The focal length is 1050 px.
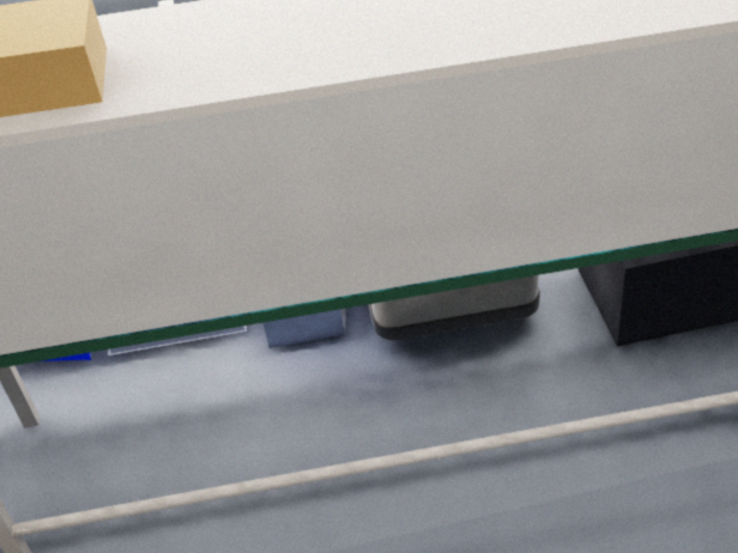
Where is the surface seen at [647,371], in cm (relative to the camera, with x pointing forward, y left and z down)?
(290.1, -77.7, 26.5)

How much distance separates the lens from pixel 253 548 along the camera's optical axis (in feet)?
8.533

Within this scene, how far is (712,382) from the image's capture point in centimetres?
284.9

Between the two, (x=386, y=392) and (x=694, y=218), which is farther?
(x=386, y=392)

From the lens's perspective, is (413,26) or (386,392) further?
(386,392)

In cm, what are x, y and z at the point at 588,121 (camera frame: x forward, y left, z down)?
(192.6, -40.2, -28.3)

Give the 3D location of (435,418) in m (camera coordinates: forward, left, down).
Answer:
(2.852, -0.181, 0.387)

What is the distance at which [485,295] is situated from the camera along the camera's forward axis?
9.601 ft

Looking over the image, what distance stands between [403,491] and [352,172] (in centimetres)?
106.4

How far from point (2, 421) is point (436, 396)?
1.225 meters

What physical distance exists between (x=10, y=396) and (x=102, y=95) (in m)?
1.346

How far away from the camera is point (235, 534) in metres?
2.638

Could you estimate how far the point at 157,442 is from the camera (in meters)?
2.885

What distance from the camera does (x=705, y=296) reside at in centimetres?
291.2

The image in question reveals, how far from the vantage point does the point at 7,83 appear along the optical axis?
1.759 m

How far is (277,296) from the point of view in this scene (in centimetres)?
212.1

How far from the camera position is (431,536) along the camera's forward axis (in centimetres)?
257.4

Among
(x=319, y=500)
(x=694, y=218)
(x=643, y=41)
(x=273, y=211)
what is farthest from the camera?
(x=319, y=500)

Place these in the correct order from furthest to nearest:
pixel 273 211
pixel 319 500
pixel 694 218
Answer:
1. pixel 319 500
2. pixel 694 218
3. pixel 273 211

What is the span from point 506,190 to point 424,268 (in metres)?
0.238

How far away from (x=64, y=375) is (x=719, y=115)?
2014 millimetres

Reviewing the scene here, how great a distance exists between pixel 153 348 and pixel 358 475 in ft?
2.632

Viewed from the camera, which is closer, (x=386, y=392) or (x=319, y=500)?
(x=319, y=500)
